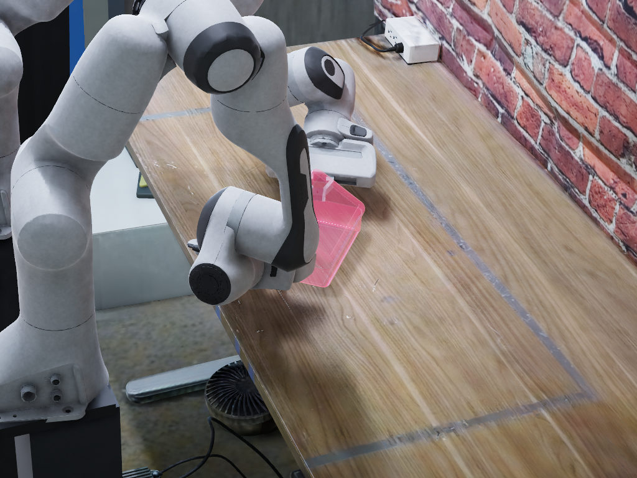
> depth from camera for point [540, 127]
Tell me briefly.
Maybe 9.5 feet.
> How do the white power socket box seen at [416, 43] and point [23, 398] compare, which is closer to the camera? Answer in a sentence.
That would be point [23, 398].
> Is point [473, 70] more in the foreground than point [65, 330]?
no
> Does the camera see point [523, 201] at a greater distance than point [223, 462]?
no
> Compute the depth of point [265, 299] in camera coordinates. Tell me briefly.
Depth: 8.2 feet.
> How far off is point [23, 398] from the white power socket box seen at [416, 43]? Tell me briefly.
Roughly 4.5 feet in a straight line.
